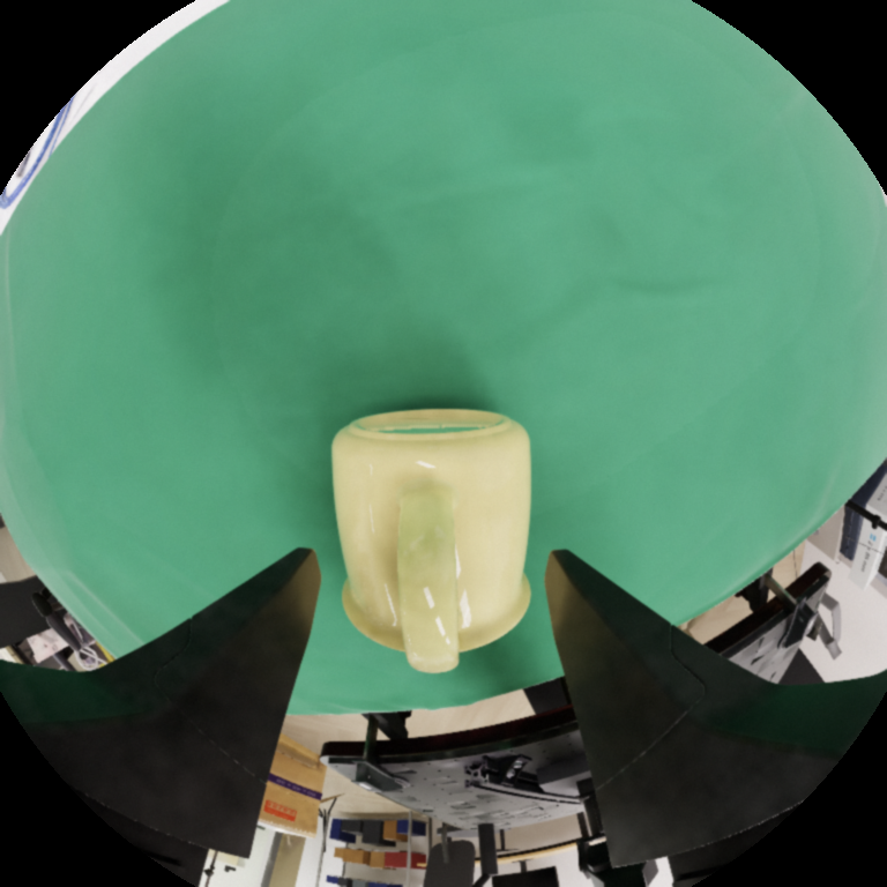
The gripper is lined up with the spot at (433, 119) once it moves 0 inches left and 7 inches up.
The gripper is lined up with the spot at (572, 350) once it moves 3 inches right and 2 inches up.
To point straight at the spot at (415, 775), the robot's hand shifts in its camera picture down.
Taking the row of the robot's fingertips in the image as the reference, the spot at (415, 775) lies below it.
